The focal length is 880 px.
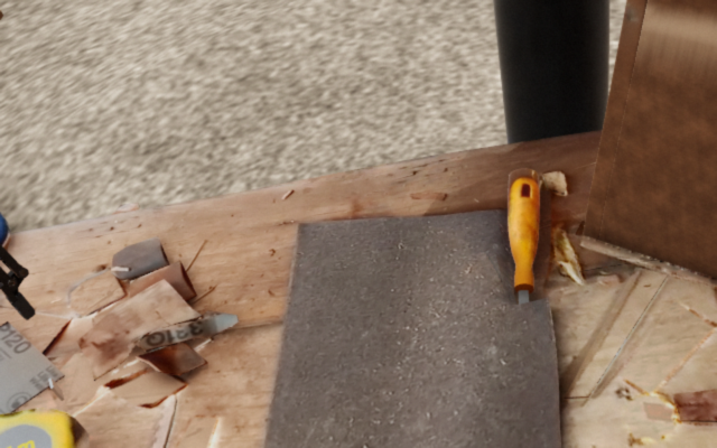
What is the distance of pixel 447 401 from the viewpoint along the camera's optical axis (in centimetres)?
54.6

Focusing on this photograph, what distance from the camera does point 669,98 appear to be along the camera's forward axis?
49.5 centimetres

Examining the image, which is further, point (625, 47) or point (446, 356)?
point (446, 356)

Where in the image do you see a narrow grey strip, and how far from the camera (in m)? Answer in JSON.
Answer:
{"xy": [173, 335], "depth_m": 0.621}

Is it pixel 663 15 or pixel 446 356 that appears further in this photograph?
pixel 446 356

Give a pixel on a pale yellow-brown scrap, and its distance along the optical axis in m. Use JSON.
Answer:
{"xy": [567, 261], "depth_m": 0.602}

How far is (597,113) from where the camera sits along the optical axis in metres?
1.066

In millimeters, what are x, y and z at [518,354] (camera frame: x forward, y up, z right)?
(548, -81, 99)

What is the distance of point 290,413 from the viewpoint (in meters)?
0.565

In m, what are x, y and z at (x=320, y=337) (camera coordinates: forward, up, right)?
(0.599, -0.077, -0.026)

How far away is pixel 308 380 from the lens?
57.9 centimetres

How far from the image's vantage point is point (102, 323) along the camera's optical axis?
2.125ft

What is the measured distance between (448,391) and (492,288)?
78 millimetres

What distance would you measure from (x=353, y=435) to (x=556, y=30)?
57.5 centimetres

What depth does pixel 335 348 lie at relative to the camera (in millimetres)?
591

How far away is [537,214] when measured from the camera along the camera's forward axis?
0.614m

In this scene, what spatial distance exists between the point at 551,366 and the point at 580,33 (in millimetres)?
533

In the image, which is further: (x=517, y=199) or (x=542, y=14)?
(x=542, y=14)

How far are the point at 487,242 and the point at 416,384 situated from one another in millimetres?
117
